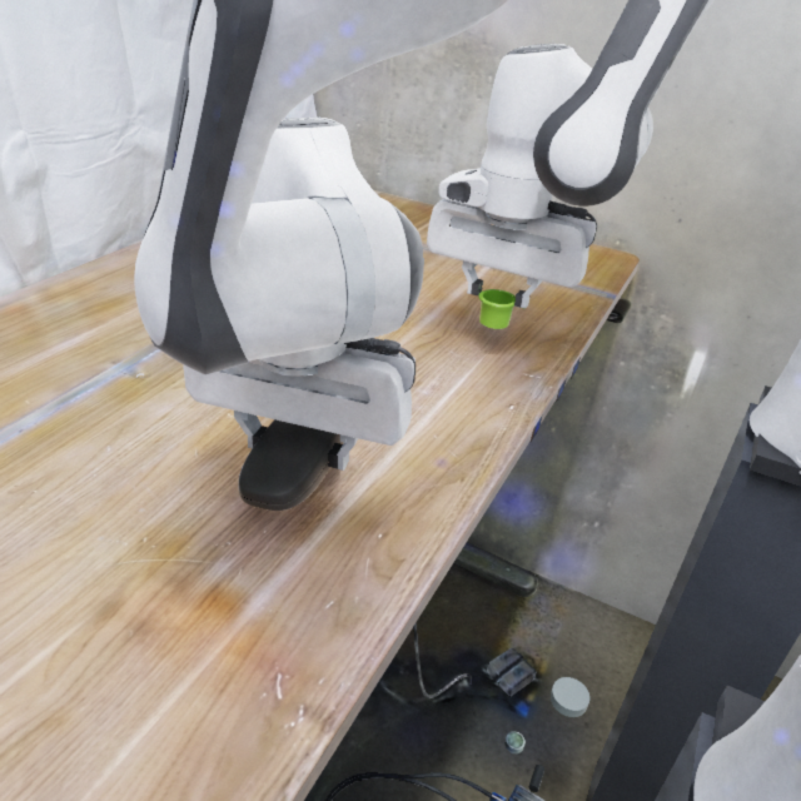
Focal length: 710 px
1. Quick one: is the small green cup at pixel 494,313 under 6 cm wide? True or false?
True
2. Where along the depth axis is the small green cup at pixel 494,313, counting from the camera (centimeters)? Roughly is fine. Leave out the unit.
91
